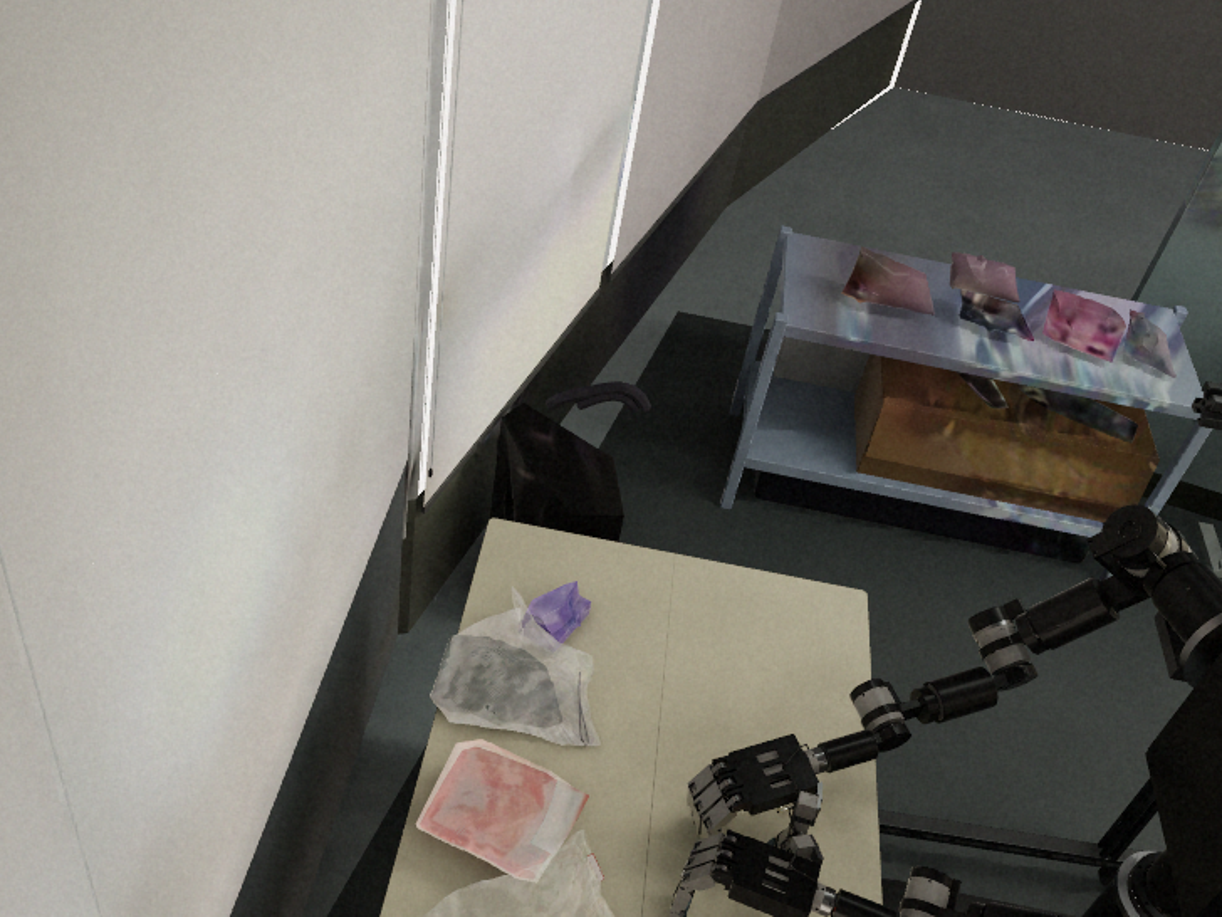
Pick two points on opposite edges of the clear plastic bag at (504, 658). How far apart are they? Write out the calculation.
True span ≈ 27.1 cm
Edges: (446, 647), (590, 676)
Apparent span = √((590 - 446)² + (676 - 647)²) = 147 px
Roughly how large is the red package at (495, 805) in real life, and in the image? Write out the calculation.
True span ≈ 22.6 cm
Edges: (439, 777), (563, 839)
Apparent span = √((563 - 439)² + (839 - 777)²) = 139 px
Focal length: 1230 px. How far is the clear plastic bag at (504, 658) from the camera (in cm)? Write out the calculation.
Distance = focal length × true span / apparent span = 1230 × 27.1 / 147 = 226.8 cm
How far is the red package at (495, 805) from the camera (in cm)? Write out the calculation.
Distance = focal length × true span / apparent span = 1230 × 22.6 / 139 = 200.0 cm
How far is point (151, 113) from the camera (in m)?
1.08
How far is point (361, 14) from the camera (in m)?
1.69
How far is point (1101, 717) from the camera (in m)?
3.40
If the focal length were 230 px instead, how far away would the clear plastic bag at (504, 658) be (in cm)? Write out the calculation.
Distance = focal length × true span / apparent span = 230 × 27.1 / 147 = 42.4 cm
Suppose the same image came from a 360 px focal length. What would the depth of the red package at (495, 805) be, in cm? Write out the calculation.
Distance = focal length × true span / apparent span = 360 × 22.6 / 139 = 58.5 cm
